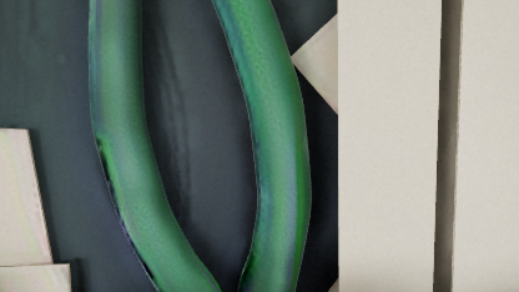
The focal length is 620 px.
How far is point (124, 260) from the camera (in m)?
0.192
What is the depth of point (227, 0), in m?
0.161
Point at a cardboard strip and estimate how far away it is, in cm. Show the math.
Pixel: (371, 196)
Edge pixels: (338, 194), (435, 194)
Span in the image = 435 - 338 = 97 px
Actual span ~ 2.6 cm
Distance from the camera = focal length * actual span / span in the image = 620 * 2.6 / 97 = 16.6 cm
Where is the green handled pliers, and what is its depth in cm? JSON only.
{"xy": [277, 110], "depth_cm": 16.7}
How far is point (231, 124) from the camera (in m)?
0.183
